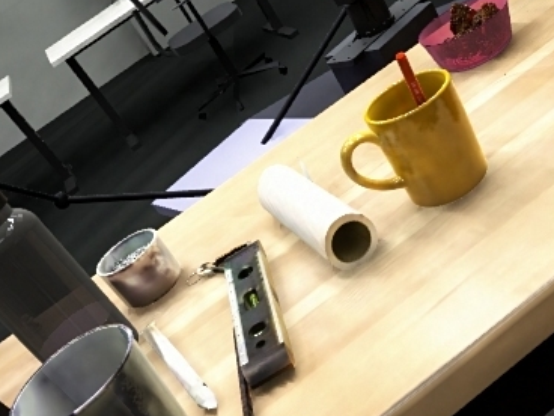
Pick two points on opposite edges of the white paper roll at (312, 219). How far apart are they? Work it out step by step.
Actual span ≈ 5.4 cm
Endpoints: (298, 236), (333, 196)
Apparent span = √((333 - 298)² + (236 - 196)²) = 53 px
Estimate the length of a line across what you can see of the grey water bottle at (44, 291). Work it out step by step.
Actual span ≈ 8.9 cm
Endpoints: (6, 326), (78, 263)
Apparent span = √((78 - 6)² + (326 - 263)²) = 96 px
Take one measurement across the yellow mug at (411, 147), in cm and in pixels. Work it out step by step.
Actual span ≈ 12.1 cm
Endpoints: (347, 176), (469, 121)
Apparent span = √((469 - 347)² + (176 - 121)²) = 134 px
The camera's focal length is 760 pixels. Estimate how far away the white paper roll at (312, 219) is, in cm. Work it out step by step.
Depth = focal length × actual span / apparent span = 760 × 5.4 / 53 = 77.4 cm
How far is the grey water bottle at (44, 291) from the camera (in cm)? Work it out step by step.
Depth = focal length × actual span / apparent span = 760 × 8.9 / 96 = 70.5 cm
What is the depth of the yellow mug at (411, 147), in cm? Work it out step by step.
Depth = focal length × actual span / apparent span = 760 × 12.1 / 134 = 68.6 cm
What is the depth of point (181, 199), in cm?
162.1
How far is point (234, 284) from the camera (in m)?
0.76
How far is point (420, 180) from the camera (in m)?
0.70
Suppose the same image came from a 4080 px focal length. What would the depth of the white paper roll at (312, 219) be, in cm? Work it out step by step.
Depth = focal length × actual span / apparent span = 4080 × 5.4 / 53 = 415.7 cm
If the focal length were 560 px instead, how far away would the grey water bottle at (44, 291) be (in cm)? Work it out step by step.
Depth = focal length × actual span / apparent span = 560 × 8.9 / 96 = 51.9 cm
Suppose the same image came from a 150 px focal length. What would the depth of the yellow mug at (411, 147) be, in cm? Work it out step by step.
Depth = focal length × actual span / apparent span = 150 × 12.1 / 134 = 13.5 cm
